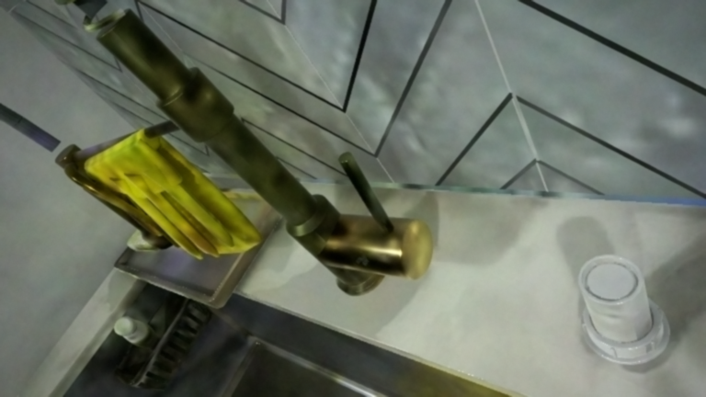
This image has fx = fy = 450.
Am I right that the faucet lever at column 352, row 168 is closer to the camera than the yellow cloth at column 160, row 175, or not?
Answer: yes
Of the two, pixel column 274, row 300 and pixel column 686, row 339, which is closest to the camera?
Answer: pixel column 686, row 339
Less than 50 centimeters between the lens and pixel column 196, row 82?
Answer: yes
Depth of pixel column 629, row 28 from the viewer? Round it.
Answer: 22 centimeters
please estimate depth for pixel column 287, row 377
Round it.
Answer: 67 centimeters
